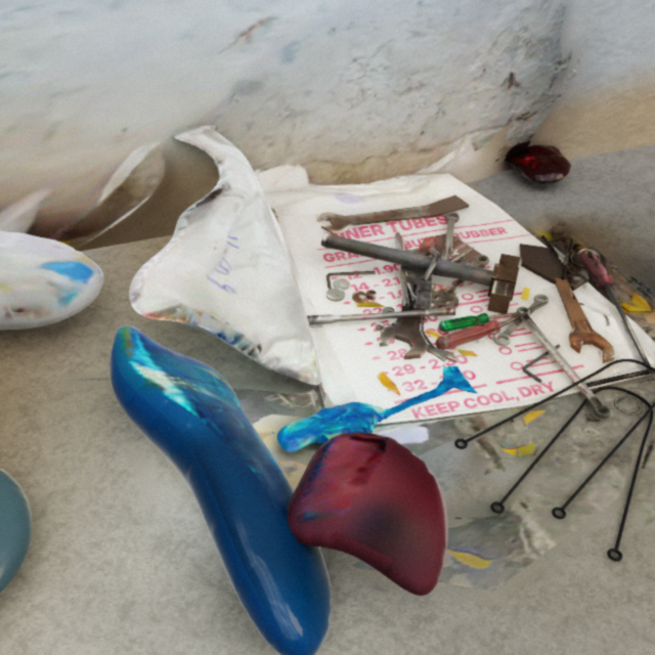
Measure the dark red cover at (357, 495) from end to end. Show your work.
Real size ≈ 15.9 cm
Opposite edges: (304, 472), (448, 536)
Apparent size = √((448 − 304)² + (536 − 472)²) = 158 px
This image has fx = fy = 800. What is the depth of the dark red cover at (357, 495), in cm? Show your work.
Depth = focal length × real size / apparent size = 800 × 15.9 / 158 = 80.5 cm
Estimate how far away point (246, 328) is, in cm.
105.7
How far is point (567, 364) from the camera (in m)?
1.089
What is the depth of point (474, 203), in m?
1.403
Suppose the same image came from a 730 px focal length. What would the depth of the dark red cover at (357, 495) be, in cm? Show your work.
Depth = focal length × real size / apparent size = 730 × 15.9 / 158 = 73.5 cm
